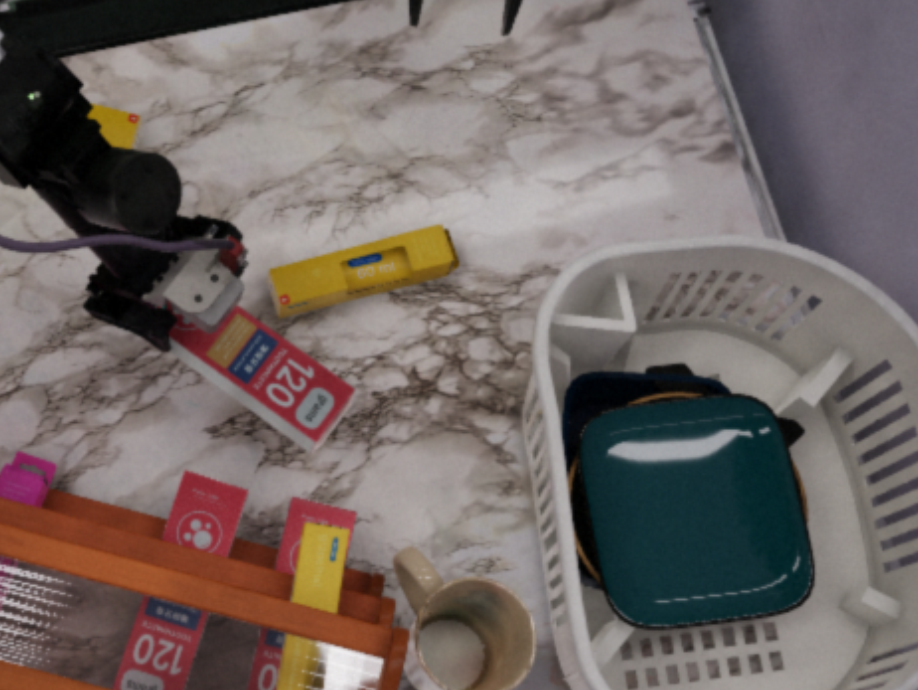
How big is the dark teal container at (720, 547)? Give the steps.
Physical span: about 18.8 cm
Edges: (674, 397), (715, 623)
Span in the image = sqrt((715 - 674)^2 + (623 - 397)^2) = 230 px
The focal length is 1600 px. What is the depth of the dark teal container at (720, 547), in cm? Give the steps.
Depth = focal length * physical span / span in the image = 1600 * 18.8 / 230 = 130.8 cm
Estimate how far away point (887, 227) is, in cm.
135.4
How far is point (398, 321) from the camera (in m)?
1.433
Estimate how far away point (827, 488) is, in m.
1.401
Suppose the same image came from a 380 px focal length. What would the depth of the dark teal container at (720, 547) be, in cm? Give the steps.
Depth = focal length * physical span / span in the image = 380 * 18.8 / 230 = 31.1 cm
